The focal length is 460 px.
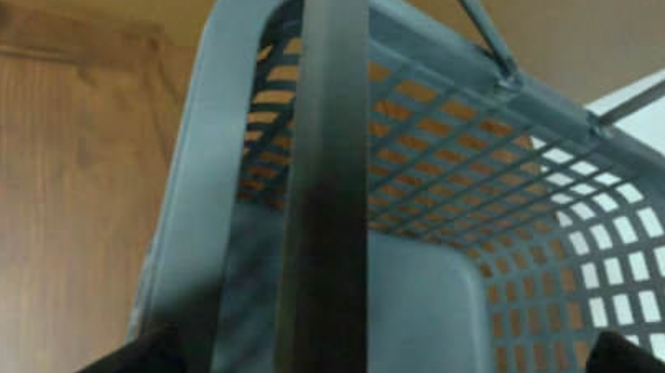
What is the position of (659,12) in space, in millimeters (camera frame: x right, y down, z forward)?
(374, -199, 464)

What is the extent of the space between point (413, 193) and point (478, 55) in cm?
16.1

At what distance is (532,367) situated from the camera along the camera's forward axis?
453 millimetres

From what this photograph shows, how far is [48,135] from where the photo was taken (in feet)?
1.247

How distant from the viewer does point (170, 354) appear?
0.291ft

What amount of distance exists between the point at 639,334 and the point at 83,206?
1.542ft

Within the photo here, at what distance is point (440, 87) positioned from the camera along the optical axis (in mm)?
260

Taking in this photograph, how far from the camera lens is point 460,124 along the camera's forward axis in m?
0.294

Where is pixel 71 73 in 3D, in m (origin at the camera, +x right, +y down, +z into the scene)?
(-0.212, -0.097, 0.403)

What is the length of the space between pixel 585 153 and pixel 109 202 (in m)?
0.373

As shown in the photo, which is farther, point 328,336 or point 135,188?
point 135,188

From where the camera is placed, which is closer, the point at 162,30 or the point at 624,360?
the point at 624,360

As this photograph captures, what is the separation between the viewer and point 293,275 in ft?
0.243

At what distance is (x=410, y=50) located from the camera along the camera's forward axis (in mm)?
234

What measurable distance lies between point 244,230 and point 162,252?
28.4 cm

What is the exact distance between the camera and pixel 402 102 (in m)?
0.273

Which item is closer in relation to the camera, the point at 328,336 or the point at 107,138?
the point at 328,336
